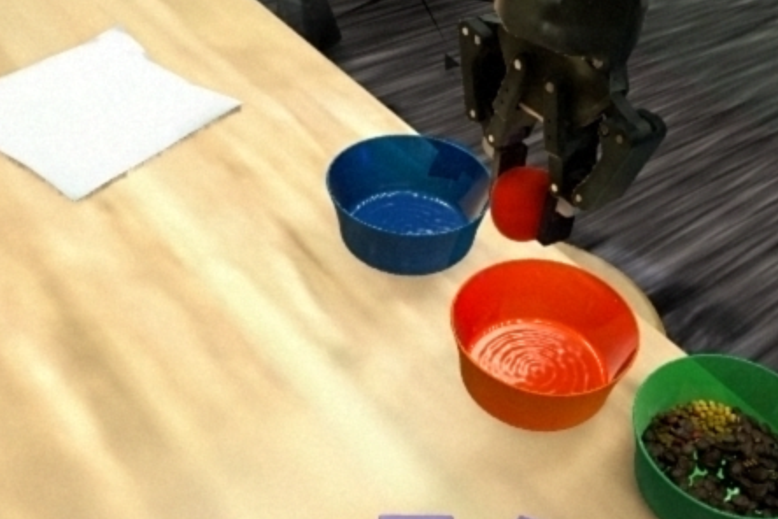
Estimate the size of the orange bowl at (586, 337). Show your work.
Real size ≈ 11.8 cm
Edge pixels: (457, 344), (639, 344)
Size in pixels = 639 - 457 = 182 px
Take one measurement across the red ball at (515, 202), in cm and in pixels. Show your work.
Real size ≈ 4.2 cm
Edge pixels: (507, 238), (525, 166)
Size in pixels = sqrt((525 - 507)^2 + (238 - 166)^2) = 74 px
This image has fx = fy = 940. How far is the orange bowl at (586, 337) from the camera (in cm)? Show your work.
Distance = focal length * real size / size in pixels = 940 * 11.8 / 182 = 60.9 cm
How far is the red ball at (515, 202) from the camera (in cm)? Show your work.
Distance = focal length * real size / size in pixels = 940 * 4.2 / 74 = 53.4 cm
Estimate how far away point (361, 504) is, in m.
0.533
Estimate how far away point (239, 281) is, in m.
0.651
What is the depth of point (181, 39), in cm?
87.6
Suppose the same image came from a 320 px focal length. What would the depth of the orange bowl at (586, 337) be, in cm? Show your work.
Distance = focal length * real size / size in pixels = 320 * 11.8 / 182 = 20.7 cm
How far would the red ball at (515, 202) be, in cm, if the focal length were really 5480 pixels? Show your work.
Distance = focal length * real size / size in pixels = 5480 * 4.2 / 74 = 311.0 cm
